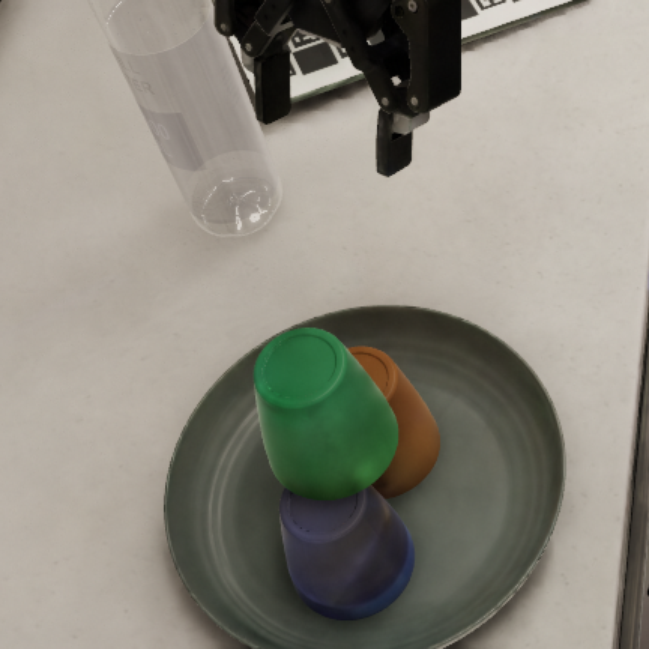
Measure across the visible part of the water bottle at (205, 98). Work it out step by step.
Physical size ≈ 7.1 cm
Edge pixels: (148, 126), (242, 81)
Apparent size = √((242 − 148)² + (126 − 81)²) = 104 px
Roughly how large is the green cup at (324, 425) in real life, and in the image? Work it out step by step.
Physical size ≈ 10.0 cm
Edge pixels: (279, 335), (358, 492)
Apparent size = √((358 − 279)² + (492 − 335)²) = 176 px
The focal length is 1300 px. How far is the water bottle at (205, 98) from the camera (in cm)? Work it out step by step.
Depth = focal length × physical size ÷ apparent size = 1300 × 7.1 ÷ 104 = 88.8 cm
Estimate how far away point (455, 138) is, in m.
0.98
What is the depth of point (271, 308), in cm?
92.2
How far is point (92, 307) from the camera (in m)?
0.95
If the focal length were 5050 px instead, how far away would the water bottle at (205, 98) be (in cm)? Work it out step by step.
Depth = focal length × physical size ÷ apparent size = 5050 × 7.1 ÷ 104 = 344.8 cm
